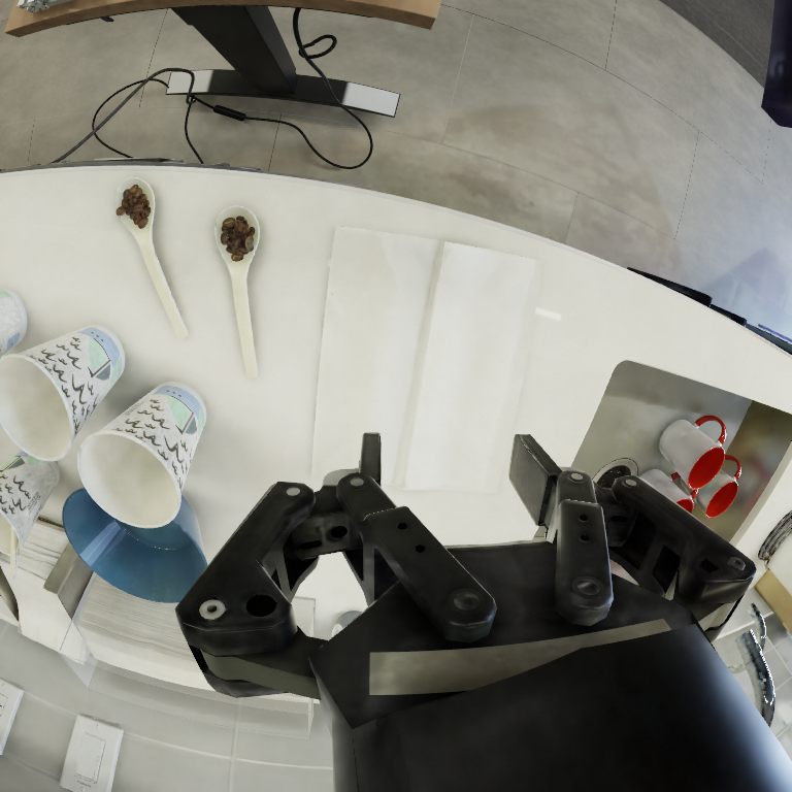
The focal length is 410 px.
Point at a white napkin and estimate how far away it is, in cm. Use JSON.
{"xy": [413, 380], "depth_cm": 35.5}
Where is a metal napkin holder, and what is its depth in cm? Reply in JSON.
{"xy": [72, 585], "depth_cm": 34.2}
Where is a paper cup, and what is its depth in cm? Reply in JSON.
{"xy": [132, 476], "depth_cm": 29.2}
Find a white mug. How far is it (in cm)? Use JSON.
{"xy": [700, 467], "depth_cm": 60.2}
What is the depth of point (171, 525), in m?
0.403
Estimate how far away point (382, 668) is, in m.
0.057
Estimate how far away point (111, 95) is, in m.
0.750
